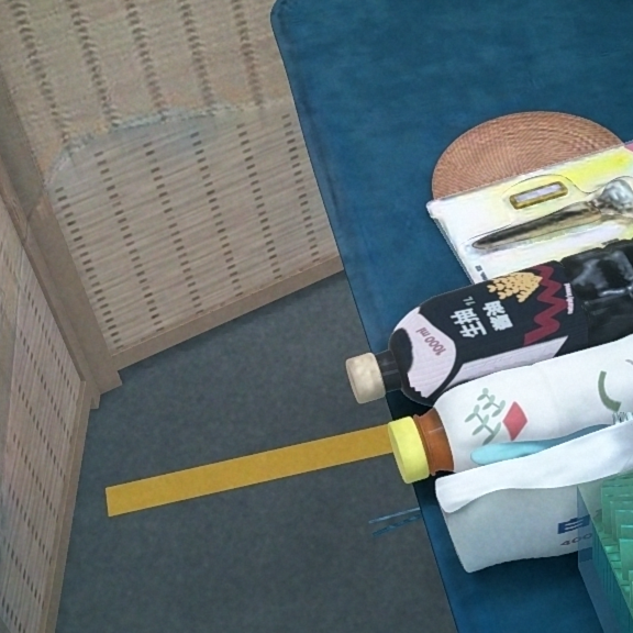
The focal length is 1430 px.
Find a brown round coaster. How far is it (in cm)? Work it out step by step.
Pixel: (506, 155)
Edges: (435, 167), (592, 120)
Span in pixels = sqrt((592 - 435)^2 + (167 - 120)^2) = 164 px
Real span: about 13.4 cm
Depth = focal length * real span / span in pixels = 1430 * 13.4 / 164 = 116.8 cm
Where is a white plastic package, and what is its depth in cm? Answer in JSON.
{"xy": [507, 531], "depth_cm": 86.5}
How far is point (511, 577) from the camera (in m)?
0.896
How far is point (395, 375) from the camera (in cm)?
96.1
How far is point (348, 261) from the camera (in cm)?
109.6
